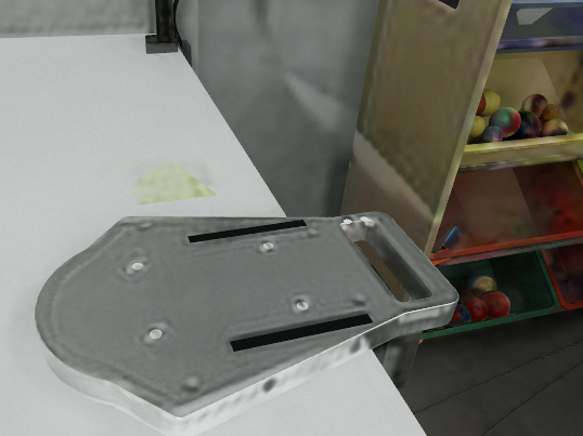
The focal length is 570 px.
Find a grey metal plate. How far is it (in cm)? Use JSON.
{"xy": [146, 307], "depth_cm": 36.8}
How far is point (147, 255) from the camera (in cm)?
41.0
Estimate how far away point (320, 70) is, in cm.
112.9
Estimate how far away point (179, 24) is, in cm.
87.6
